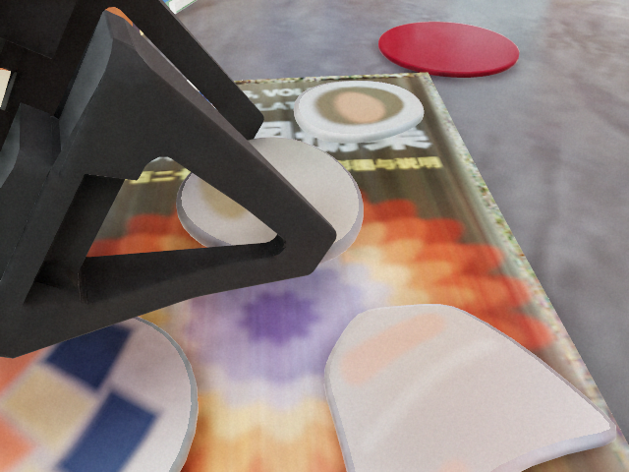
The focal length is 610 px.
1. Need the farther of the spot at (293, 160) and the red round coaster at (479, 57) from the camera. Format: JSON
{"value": "red round coaster at (479, 57)"}
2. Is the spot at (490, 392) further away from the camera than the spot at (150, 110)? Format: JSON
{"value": true}
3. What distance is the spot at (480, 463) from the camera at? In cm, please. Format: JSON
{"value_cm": 13.4}
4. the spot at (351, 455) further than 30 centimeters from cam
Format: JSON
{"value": false}
